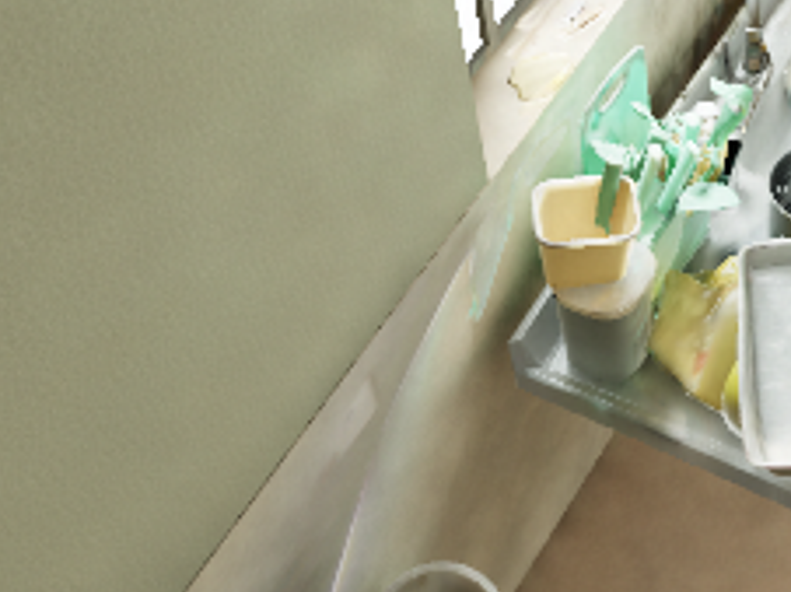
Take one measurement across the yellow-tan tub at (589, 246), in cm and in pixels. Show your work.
True size: about 14.2 cm
Edges: (581, 178), (594, 283)
Apparent size = sqrt((594 - 581)^2 + (283 - 178)^2) = 106 px
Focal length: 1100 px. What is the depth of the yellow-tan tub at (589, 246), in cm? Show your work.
Depth = focal length * true size / apparent size = 1100 * 14.2 / 106 = 147.4 cm
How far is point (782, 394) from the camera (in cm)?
148.7
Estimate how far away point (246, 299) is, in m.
1.15
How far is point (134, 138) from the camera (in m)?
0.92
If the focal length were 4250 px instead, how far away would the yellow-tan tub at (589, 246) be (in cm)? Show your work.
Depth = focal length * true size / apparent size = 4250 * 14.2 / 106 = 569.3 cm
